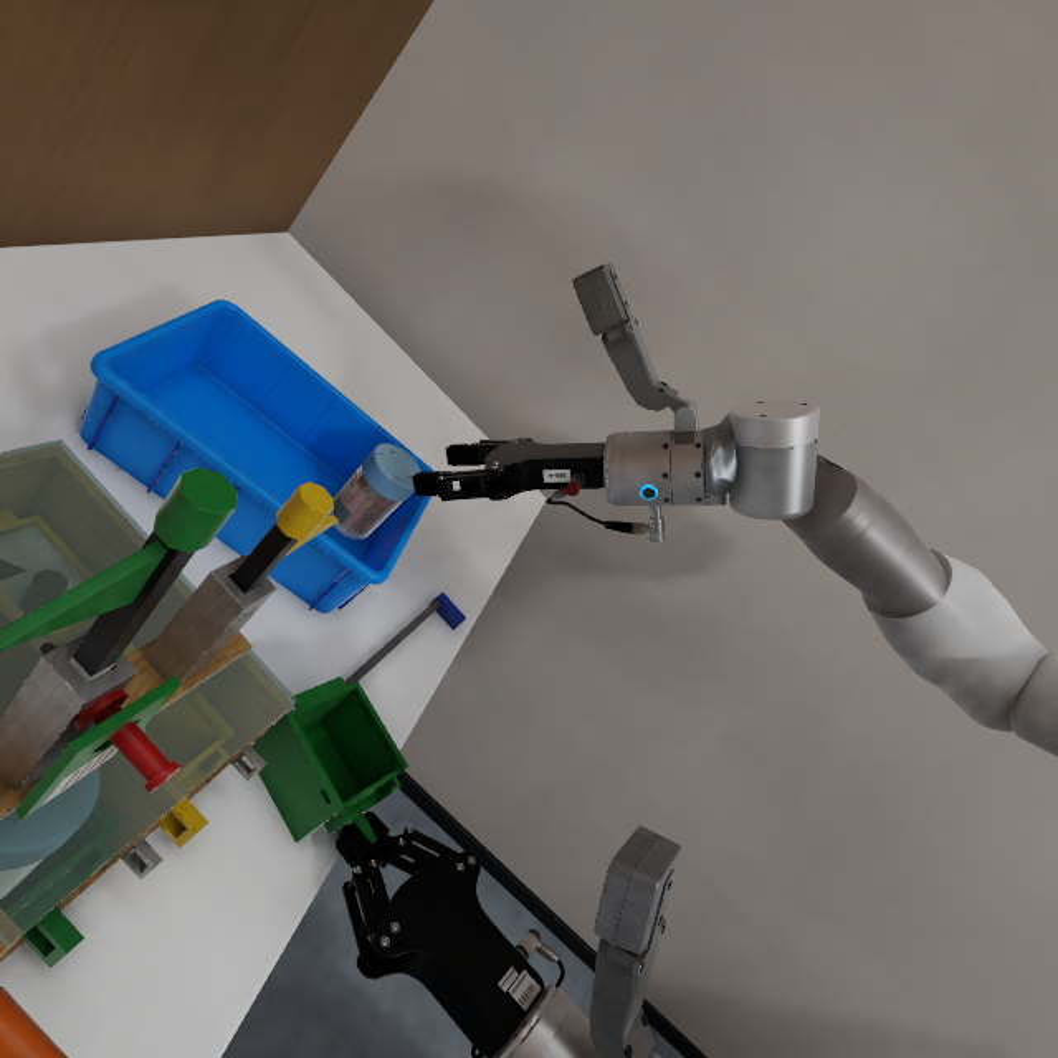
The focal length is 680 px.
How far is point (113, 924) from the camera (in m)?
0.327
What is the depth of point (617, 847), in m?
1.158
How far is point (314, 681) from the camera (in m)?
0.491
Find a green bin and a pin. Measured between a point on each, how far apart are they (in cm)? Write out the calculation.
Green bin: pixel (346, 766), depth ≈ 46.2 cm
Pin: pixel (151, 764), depth ≈ 22.4 cm
Difference across the image ≈ 8.3 cm
Depth difference = 46.2 − 22.4 = 23.8 cm
Straight-line distance = √(difference across the image² + depth difference²) = √(8.3² + 23.8²) = 25.2 cm
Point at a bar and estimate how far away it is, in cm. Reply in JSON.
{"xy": [453, 617], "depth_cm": 62.5}
